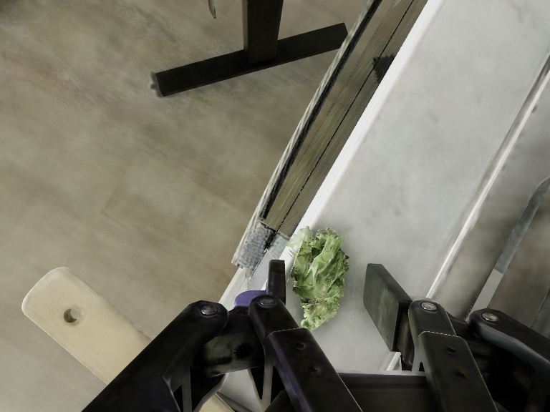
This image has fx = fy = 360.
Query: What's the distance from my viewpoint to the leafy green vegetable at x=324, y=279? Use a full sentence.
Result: The leafy green vegetable at x=324, y=279 is at a depth of 162 mm.
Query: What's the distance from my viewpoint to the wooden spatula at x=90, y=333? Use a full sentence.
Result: The wooden spatula at x=90, y=333 is at a depth of 158 mm.
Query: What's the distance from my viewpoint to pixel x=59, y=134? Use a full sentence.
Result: Pixel x=59, y=134 is at a depth of 1085 mm.
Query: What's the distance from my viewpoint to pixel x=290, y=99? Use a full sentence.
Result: Pixel x=290, y=99 is at a depth of 1149 mm.
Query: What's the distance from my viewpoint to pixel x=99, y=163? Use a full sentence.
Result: Pixel x=99, y=163 is at a depth of 1091 mm.
